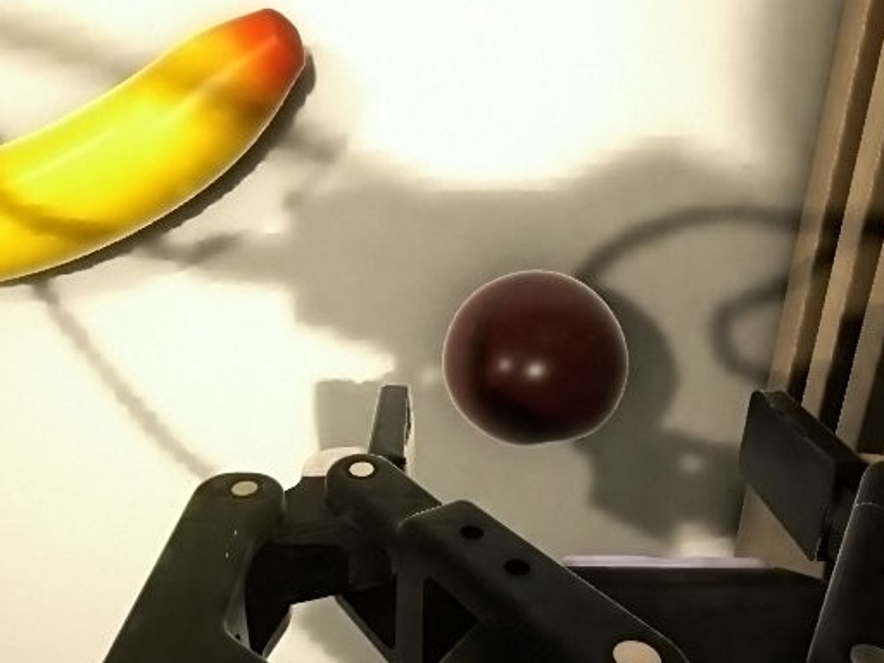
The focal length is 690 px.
[INFO] the yellow banana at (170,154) distance (gripper tips): 5 in
[INFO] end effector lateral offset to the point at (175,33): 4 in to the left
[INFO] which closer to hand, the plum or the point at (862,178): the plum
[INFO] the point at (175,33) camera range: 8 in
